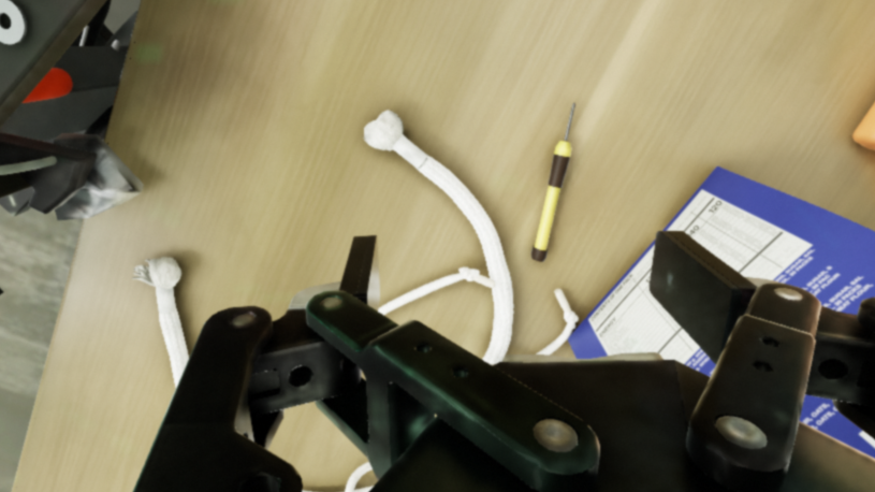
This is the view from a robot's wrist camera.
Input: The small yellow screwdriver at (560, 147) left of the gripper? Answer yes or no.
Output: No.
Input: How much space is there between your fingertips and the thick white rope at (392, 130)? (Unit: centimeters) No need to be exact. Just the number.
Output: 16
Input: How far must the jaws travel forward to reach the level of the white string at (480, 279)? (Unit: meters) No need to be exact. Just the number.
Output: 0.16
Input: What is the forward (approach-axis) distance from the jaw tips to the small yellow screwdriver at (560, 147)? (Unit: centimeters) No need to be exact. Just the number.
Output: 16
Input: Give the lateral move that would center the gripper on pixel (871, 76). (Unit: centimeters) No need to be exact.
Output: 26 to the right
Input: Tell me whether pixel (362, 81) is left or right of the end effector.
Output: left
